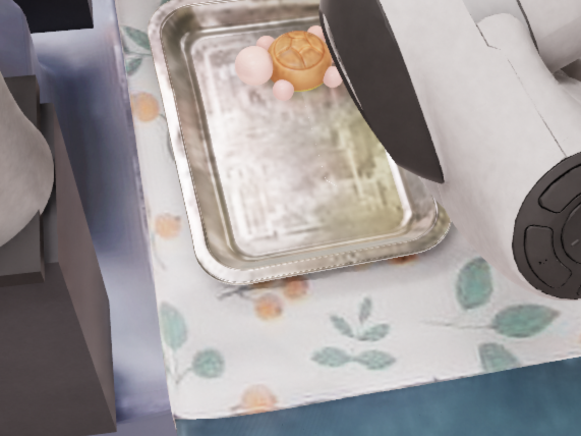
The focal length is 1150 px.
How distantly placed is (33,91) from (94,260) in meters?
0.234

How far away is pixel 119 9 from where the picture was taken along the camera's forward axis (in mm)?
936

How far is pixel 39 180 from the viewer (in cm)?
81.9

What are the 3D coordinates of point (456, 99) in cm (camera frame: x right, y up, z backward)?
(6.4, 4.6, -44.4)

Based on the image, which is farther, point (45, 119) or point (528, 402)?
point (45, 119)

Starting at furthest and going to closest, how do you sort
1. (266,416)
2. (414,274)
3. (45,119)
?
1. (45,119)
2. (414,274)
3. (266,416)

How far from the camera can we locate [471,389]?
0.767 m

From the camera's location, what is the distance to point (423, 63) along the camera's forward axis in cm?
44.5

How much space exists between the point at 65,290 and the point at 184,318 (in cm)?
11.2

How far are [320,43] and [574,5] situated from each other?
0.451m

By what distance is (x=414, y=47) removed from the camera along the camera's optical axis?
444 mm

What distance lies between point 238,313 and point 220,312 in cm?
1.3

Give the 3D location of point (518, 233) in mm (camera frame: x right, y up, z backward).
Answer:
(88, -6, -440)

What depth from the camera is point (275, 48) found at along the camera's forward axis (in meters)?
0.882

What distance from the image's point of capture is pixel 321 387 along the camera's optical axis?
767mm

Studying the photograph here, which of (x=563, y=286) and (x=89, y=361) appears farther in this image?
(x=89, y=361)

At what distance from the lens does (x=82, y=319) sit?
0.927 m
